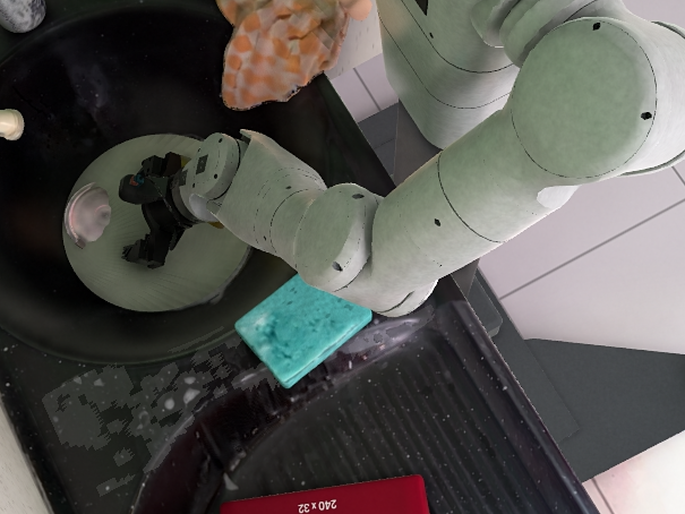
Is the separation between the round white disc located at (82, 212) and the camera under 2 metres?
=> Yes.
How far does the orange checked cloth located at (299, 31) lie from the point of view of this shot?
=> Approximately 1.3 metres.
Where along the depth axis is the point at (275, 25), counting from the camera?
=> Approximately 1.3 metres.
Of the point at (622, 373) and the point at (283, 307), which has the smaller depth?
=> The point at (283, 307).
Measure the orange checked cloth located at (299, 31) to the point at (133, 197), straight line.
=> Approximately 0.3 metres.
Not the pixel distance, the real one: how far is the round white disc located at (82, 212) from the point at (197, 160)?
=> Approximately 0.3 metres.
